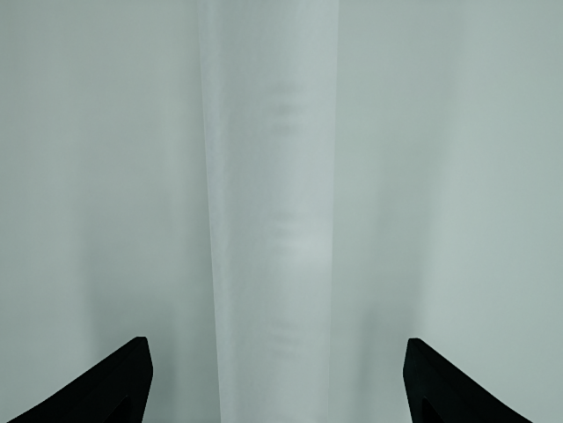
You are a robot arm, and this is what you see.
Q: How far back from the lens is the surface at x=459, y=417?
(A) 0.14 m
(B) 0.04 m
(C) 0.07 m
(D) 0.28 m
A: (C)
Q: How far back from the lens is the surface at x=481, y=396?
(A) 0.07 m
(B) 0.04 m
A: (A)
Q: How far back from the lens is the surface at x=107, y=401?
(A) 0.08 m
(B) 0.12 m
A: (A)
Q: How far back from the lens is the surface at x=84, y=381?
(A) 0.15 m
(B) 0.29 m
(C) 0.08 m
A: (C)
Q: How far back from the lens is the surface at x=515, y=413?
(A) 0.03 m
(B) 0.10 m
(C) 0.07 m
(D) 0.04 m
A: (C)
